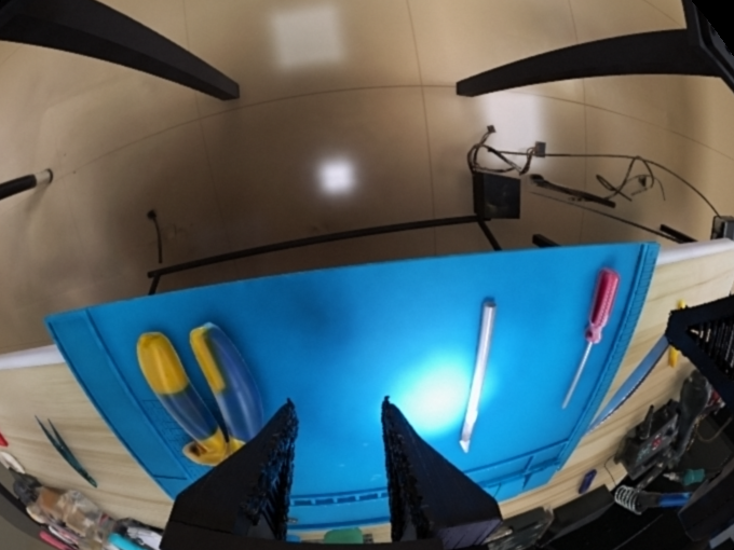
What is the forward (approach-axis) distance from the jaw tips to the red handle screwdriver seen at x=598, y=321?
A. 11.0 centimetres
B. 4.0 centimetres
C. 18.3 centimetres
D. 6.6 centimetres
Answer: B
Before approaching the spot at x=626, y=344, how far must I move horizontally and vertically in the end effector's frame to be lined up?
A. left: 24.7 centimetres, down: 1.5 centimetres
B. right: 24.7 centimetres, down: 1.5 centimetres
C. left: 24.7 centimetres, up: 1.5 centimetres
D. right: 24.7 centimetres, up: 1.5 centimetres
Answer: B
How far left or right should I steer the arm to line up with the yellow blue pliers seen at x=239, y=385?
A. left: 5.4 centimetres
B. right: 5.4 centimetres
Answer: A
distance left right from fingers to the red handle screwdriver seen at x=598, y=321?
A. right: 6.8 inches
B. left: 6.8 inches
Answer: A
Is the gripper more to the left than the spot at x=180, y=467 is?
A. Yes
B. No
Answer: B
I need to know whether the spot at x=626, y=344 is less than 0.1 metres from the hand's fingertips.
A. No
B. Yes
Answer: A
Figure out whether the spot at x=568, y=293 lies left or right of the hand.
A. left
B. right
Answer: B
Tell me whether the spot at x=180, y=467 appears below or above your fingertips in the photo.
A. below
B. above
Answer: A
